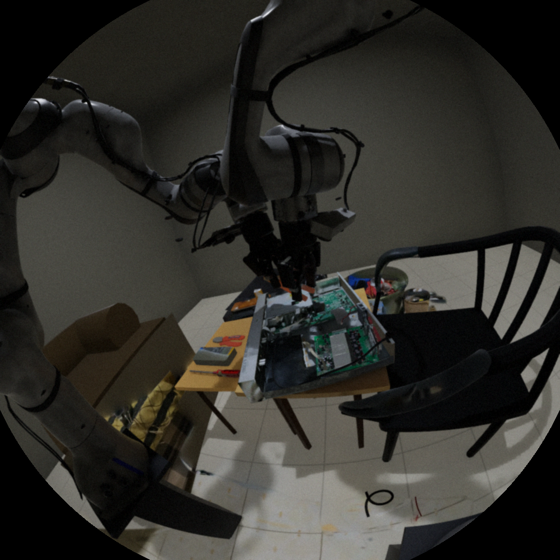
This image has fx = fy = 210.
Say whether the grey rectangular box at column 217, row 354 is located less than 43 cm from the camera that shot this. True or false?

False.

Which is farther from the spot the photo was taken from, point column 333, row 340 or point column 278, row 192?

Point column 333, row 340.

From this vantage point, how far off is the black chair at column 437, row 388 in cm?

~21.3 cm.

